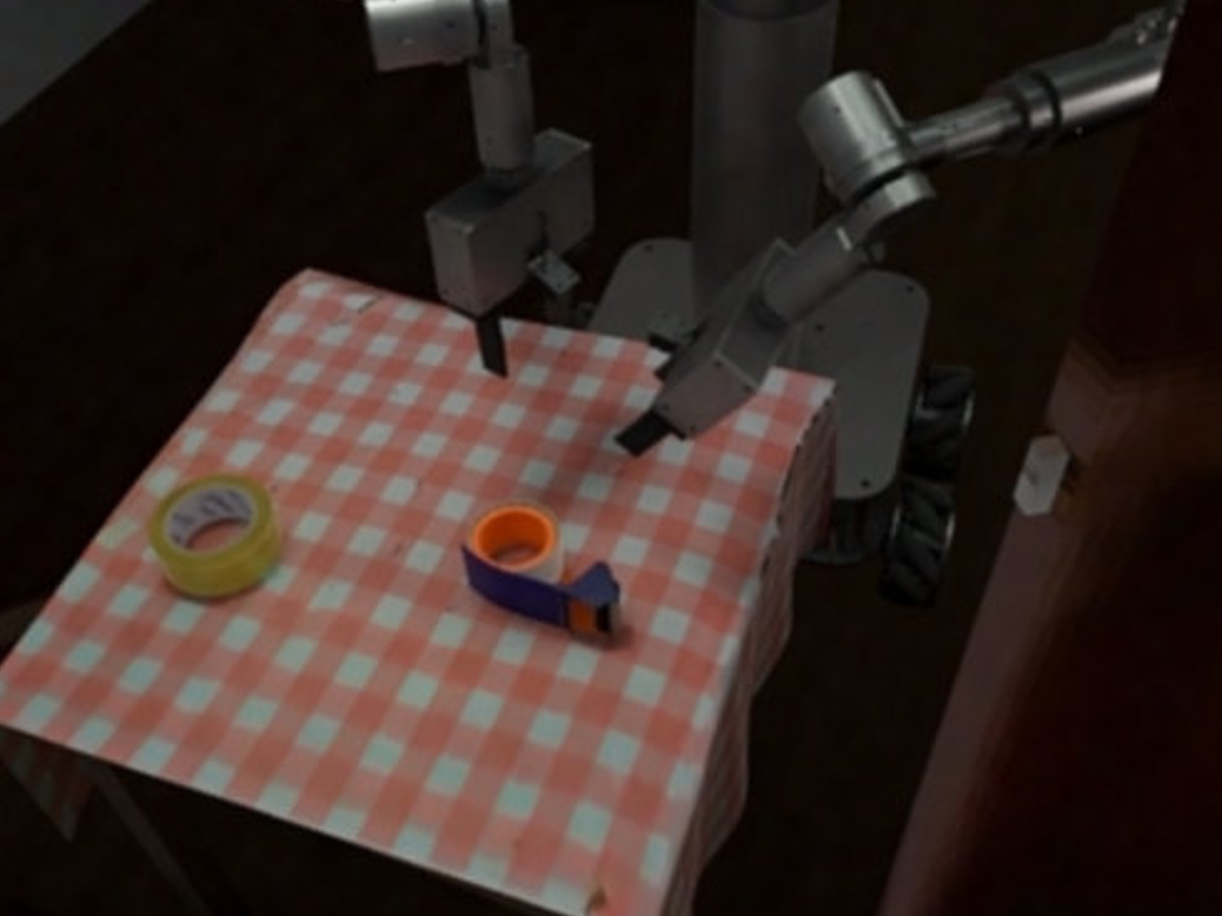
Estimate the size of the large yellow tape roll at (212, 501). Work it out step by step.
True size ≈ 10.7 cm
Edges: (161, 562), (273, 506)
Size in pixels = √((273 − 161)² + (562 − 506)²) = 125 px
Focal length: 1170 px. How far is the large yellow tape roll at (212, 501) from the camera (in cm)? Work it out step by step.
Depth = focal length × true size / size in pixels = 1170 × 10.7 / 125 = 100.2 cm
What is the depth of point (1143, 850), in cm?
82.4
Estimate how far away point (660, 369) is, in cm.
102.6
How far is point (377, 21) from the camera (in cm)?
79.4
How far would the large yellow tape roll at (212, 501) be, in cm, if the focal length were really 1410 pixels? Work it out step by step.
Depth = focal length × true size / size in pixels = 1410 × 10.7 / 125 = 120.7 cm
